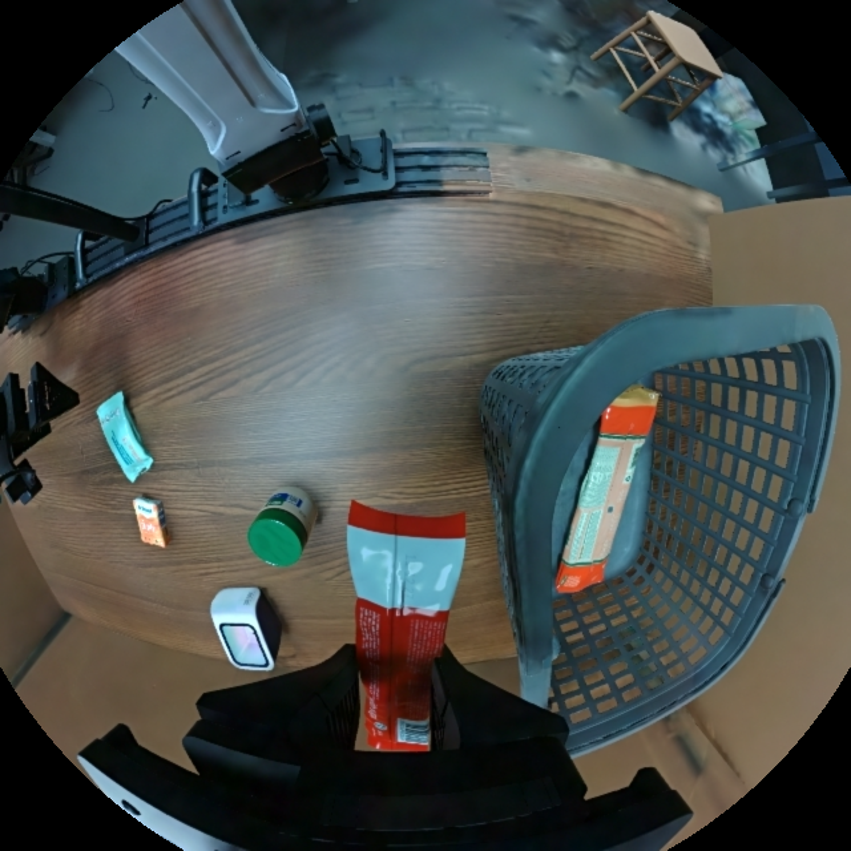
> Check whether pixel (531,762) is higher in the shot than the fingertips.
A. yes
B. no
B. no
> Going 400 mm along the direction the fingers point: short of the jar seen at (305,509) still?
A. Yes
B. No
B. No
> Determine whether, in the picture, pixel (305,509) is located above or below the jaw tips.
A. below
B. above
B. above
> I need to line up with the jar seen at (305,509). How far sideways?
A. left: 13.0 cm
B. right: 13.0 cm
A. left: 13.0 cm
